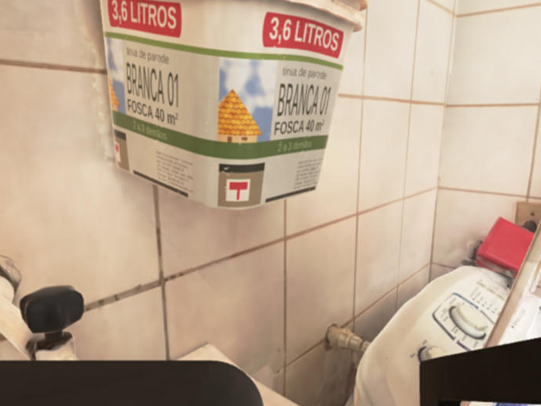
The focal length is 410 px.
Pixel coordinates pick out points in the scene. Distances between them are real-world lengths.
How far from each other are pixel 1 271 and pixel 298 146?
0.26 metres

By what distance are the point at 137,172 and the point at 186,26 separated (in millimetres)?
136

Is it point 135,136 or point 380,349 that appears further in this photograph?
point 380,349

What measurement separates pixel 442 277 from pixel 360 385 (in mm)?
339

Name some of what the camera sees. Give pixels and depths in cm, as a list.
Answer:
- white washing machine programme knob (477, 326): 65.9 cm
- black tap knob (43, 315): 21.2 cm

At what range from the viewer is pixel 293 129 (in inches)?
12.39

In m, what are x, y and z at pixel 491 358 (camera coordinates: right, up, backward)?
(0.043, -0.030, -0.077)

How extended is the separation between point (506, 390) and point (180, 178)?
0.27 m

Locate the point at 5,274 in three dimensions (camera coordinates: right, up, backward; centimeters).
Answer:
(-21.1, -5.7, -33.7)

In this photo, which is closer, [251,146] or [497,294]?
[251,146]

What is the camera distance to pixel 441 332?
63.7 centimetres

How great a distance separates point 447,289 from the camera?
75.0 cm

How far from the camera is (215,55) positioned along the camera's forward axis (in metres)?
0.26

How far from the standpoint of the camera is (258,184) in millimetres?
308

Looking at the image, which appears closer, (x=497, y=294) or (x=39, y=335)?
(x=39, y=335)

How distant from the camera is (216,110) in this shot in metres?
0.28

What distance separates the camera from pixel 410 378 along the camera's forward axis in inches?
20.90

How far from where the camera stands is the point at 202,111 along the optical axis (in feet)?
0.92
